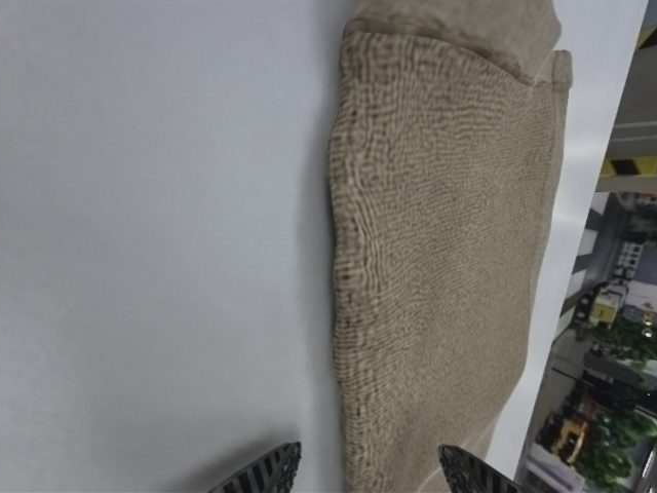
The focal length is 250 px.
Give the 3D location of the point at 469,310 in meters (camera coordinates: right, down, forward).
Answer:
(0.071, 0.032, 0.118)

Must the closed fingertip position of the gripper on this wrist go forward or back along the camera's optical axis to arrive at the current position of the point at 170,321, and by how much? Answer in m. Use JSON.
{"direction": "back", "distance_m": 0.023}

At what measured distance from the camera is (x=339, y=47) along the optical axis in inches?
2.65

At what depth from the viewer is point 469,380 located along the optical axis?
0.129m

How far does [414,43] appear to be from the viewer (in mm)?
62

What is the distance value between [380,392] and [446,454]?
0.025 metres

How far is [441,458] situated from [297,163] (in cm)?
9.9

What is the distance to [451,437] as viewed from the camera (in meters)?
0.125

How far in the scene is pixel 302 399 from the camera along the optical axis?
0.284 ft

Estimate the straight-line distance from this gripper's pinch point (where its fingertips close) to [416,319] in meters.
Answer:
0.039

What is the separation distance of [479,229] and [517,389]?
27.6 centimetres

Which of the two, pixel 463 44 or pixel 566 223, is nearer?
pixel 463 44

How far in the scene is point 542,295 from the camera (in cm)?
24.8

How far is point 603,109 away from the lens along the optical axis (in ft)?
0.778

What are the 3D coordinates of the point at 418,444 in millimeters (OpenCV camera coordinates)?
(43, 93, 113)

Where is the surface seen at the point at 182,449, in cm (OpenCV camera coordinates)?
(-3.7, 5.2, 6.7)

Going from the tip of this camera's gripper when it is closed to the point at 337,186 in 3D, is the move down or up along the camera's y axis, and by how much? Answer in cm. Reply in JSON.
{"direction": "up", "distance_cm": 7.7}

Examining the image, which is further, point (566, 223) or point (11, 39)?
point (566, 223)

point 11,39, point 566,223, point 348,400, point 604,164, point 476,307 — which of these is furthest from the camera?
point 604,164

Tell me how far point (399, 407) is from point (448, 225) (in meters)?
0.076

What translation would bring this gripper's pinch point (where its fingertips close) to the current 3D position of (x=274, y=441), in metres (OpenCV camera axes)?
(-0.031, 0.004, 0.001)

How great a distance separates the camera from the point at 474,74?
73mm

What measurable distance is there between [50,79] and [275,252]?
49 millimetres

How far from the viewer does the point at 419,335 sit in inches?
3.71

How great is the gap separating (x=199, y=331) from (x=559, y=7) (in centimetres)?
24.4

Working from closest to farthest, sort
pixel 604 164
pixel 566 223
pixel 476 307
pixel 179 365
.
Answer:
pixel 179 365
pixel 476 307
pixel 566 223
pixel 604 164

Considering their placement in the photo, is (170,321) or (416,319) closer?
(170,321)
